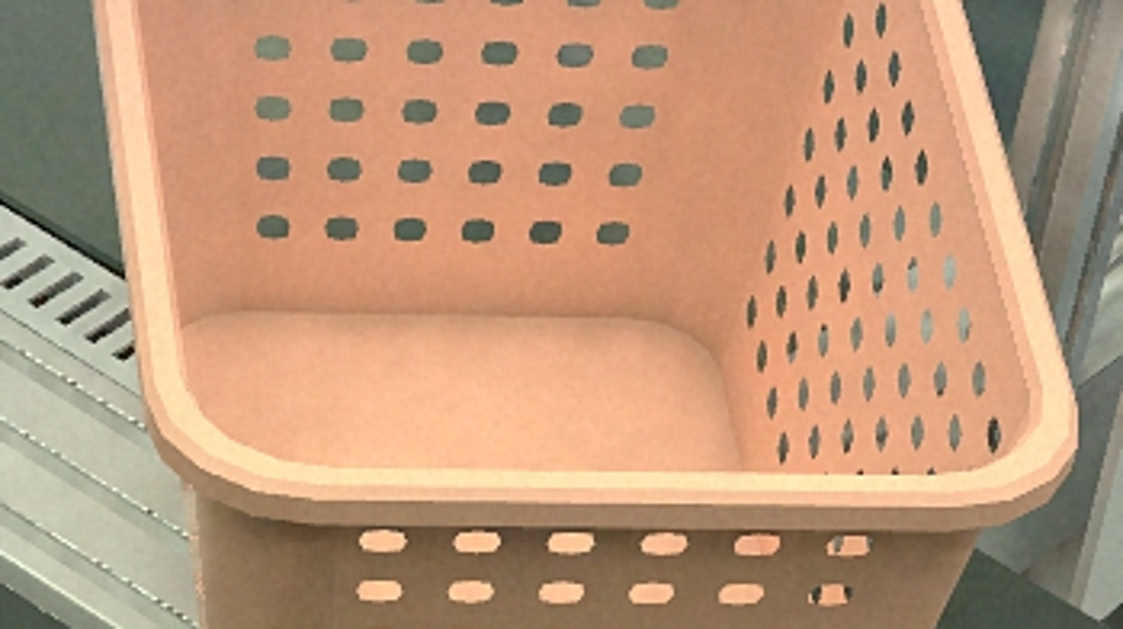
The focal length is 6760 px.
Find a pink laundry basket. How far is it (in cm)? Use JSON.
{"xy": [604, 566], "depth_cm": 183.9}
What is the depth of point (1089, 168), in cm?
208.3
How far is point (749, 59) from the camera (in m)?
2.110
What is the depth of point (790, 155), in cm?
210.2
